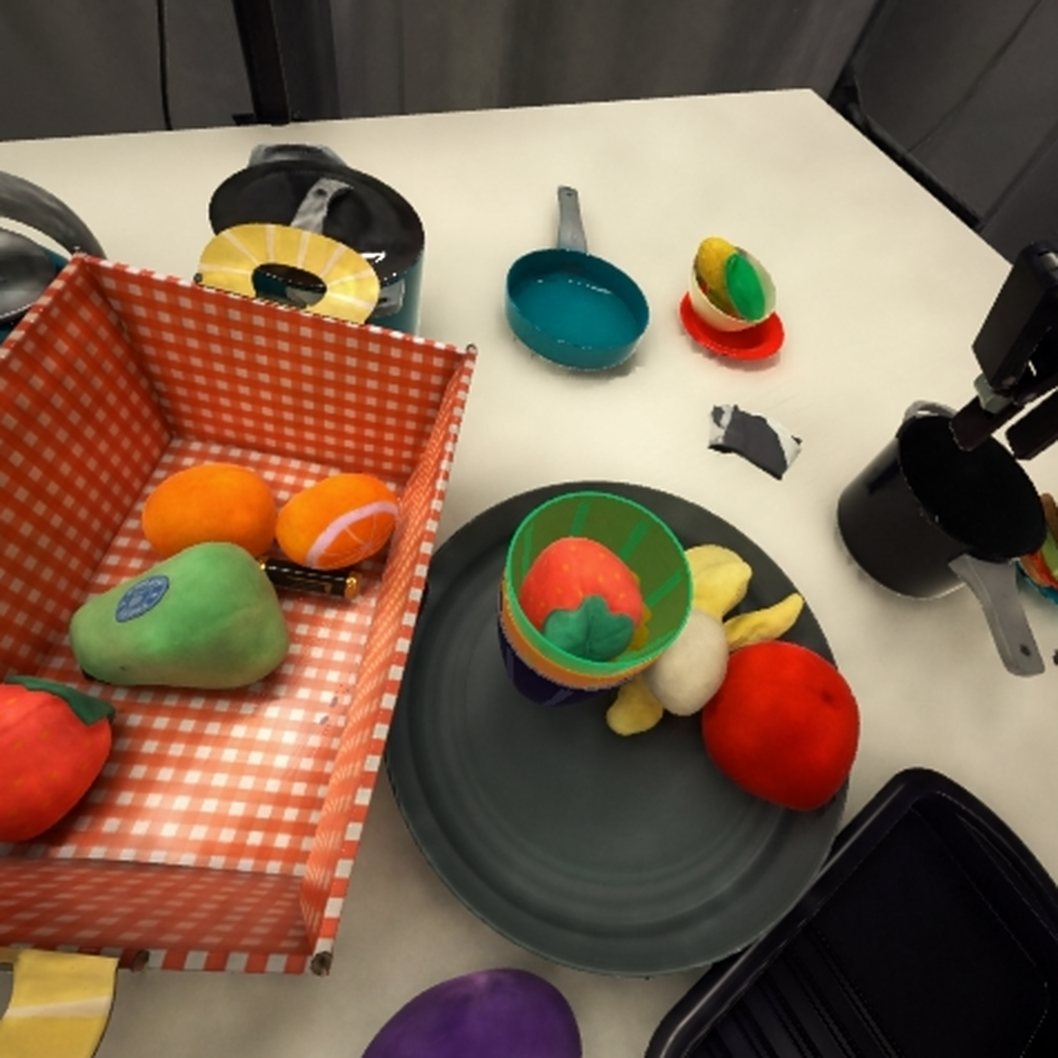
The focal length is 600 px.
Question: Let me check the distance from the black pot at (981, 516) to the purple cup at (539, 683). Use m. Leave out the unit.
Answer: 0.376

Question: Not the length, the width: how wide is the green plushy at (212, 636), in m? Leave out the unit.
Answer: 0.056

Question: So which is further, the black pot at (981, 516) or the strawberry plush toy at (41, 743)?
Answer: black pot

